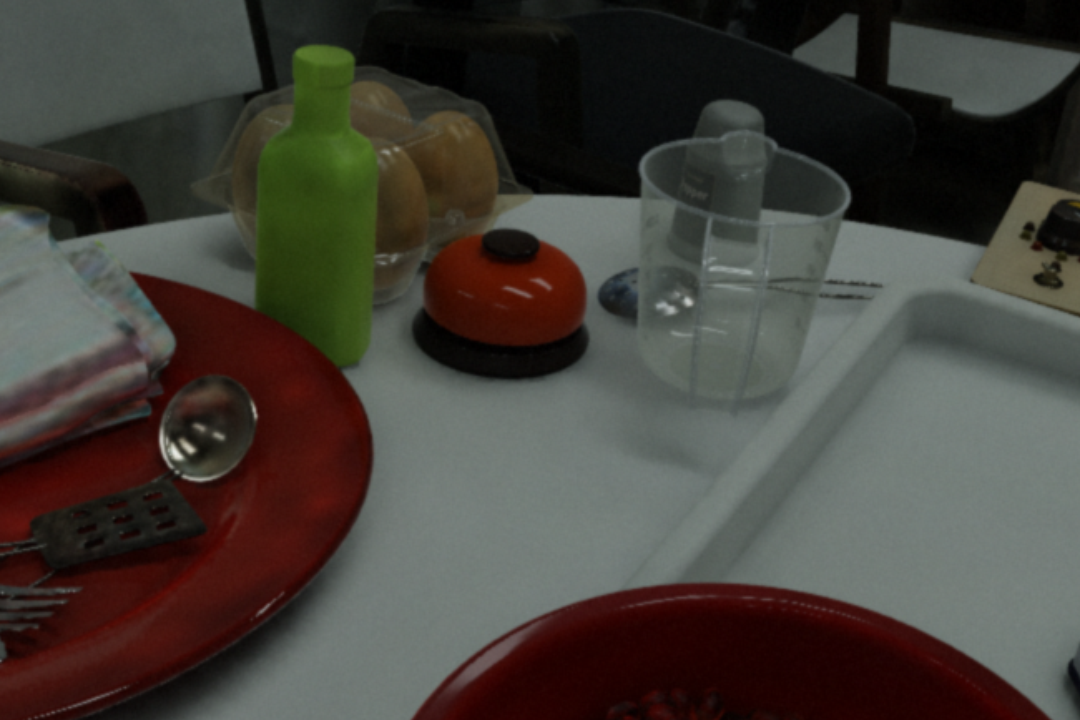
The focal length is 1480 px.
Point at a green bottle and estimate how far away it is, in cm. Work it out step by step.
Pixel: (311, 266)
Opposite edges: (257, 202), (376, 206)
Span in the image = √((376 − 257)² + (206 − 202)²) = 119 px
Physical span ≈ 4.2 cm
Distance = focal length × physical span / span in the image = 1480 × 4.2 / 119 = 52.2 cm
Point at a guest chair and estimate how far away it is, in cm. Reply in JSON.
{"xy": [972, 102], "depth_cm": 210.2}
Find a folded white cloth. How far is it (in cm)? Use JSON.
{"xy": [7, 351], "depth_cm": 48.5}
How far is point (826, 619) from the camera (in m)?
0.378
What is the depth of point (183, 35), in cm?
141.0
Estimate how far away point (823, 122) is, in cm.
166.8
